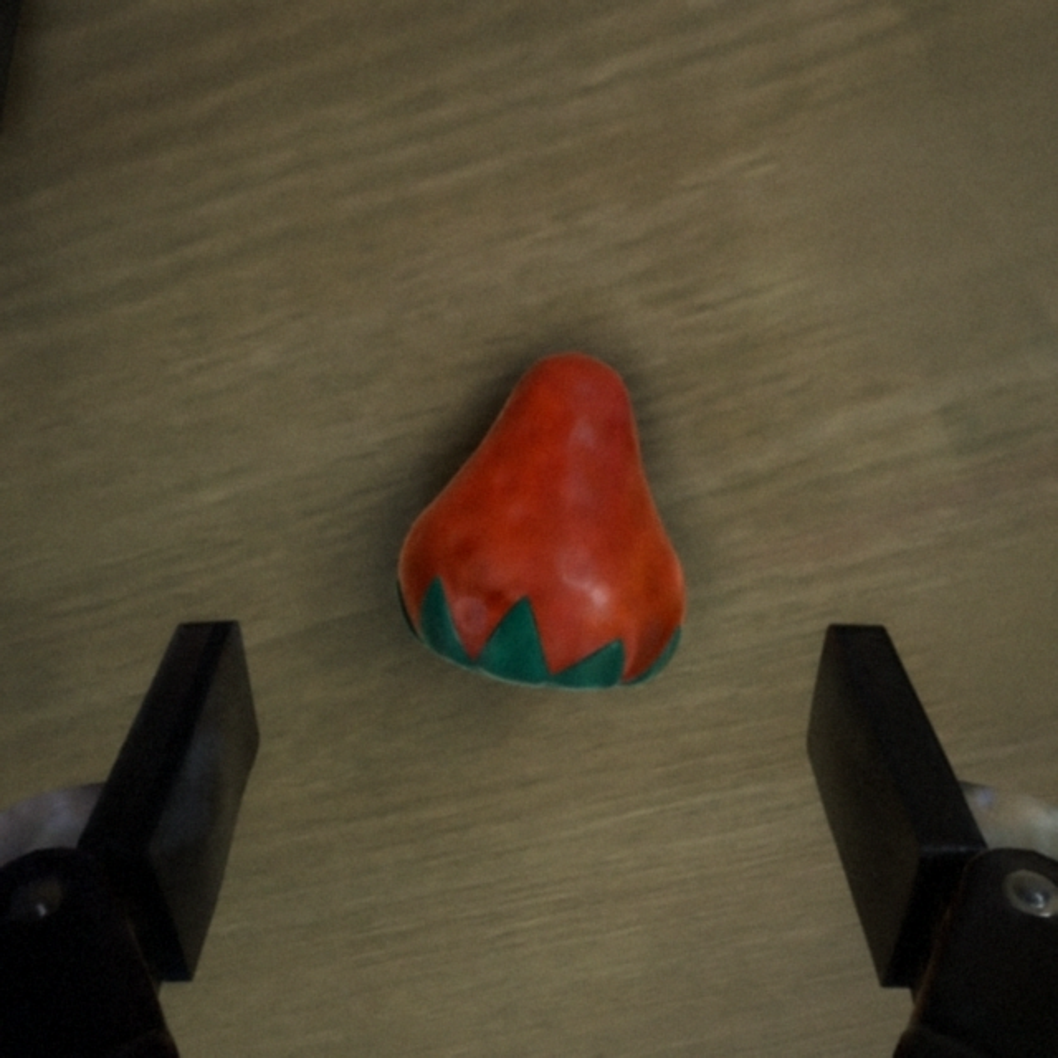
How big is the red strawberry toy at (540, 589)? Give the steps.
Real span ~ 4.2 cm
Opposite edges: (491, 426), (571, 689)
Span in pixels = sqrt((571 - 491)**2 + (689 - 426)**2) = 275 px
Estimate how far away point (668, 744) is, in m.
0.215
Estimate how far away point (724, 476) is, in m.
0.182
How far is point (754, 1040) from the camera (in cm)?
26.8
